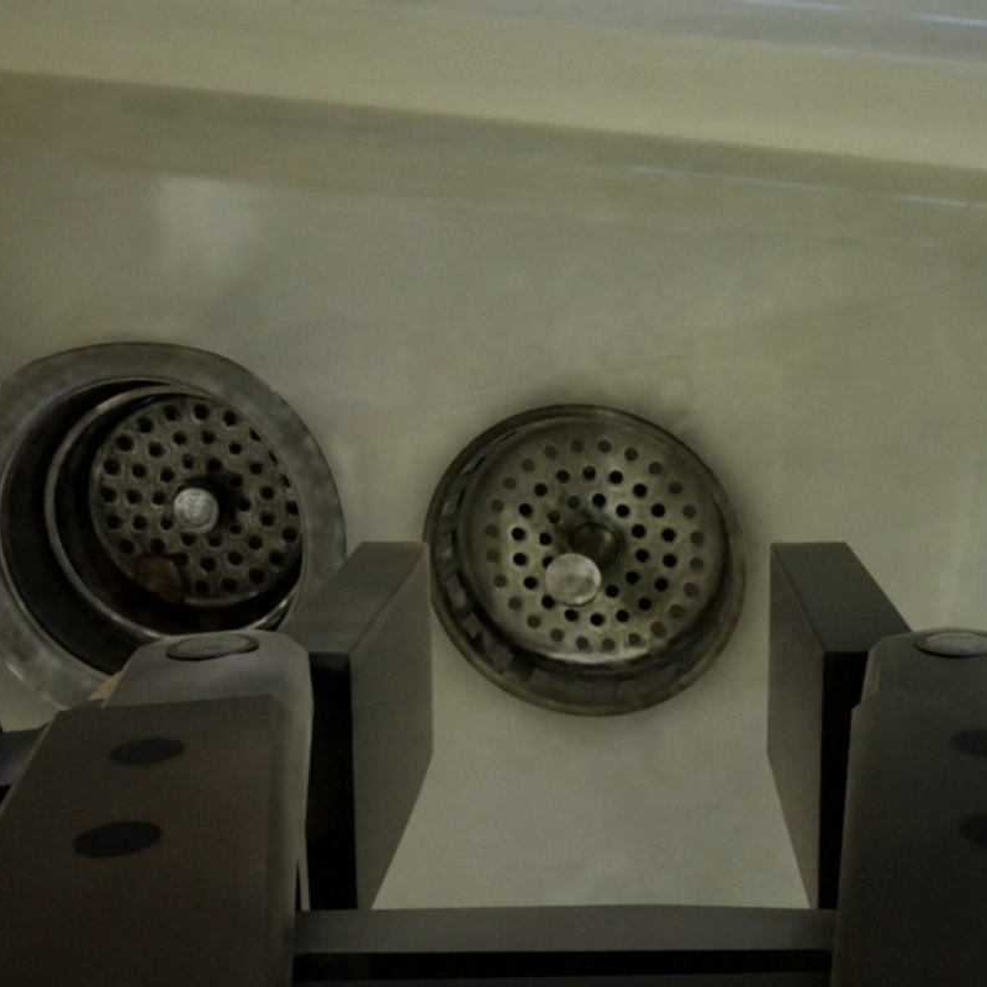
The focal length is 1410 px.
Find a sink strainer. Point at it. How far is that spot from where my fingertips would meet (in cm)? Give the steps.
Where the fingertips would meet: at (594, 647), depth ≈ 13.7 cm
Sink strainer: at (585, 575), depth ≈ 34.1 cm
Ahead = object depth - fingertip depth = 34.1 - 13.7 = 20.4 cm
Right of the fingertips ≈ -0.7 cm
Down from the fingertips ≈ 0.5 cm
Total distance = √(ahead² + right² + down²) = √(20.4² + (-0.7)² + 0.5²) = 20.4 cm
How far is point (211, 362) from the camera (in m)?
0.38
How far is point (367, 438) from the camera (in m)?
0.39
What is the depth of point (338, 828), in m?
0.10
